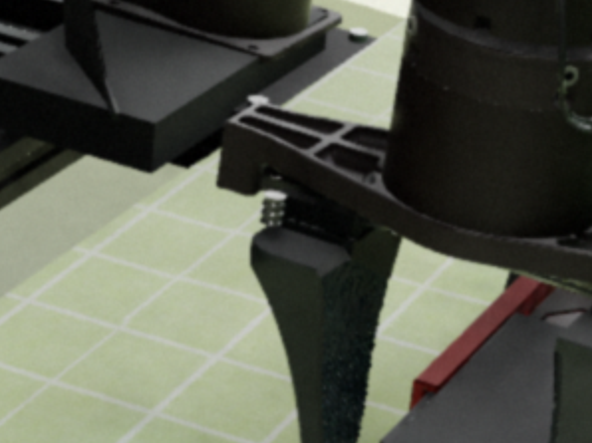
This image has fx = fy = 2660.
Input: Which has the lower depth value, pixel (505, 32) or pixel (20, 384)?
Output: pixel (505, 32)
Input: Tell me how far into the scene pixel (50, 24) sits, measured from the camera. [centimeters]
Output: 128.1
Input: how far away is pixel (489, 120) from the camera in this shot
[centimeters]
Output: 64.0
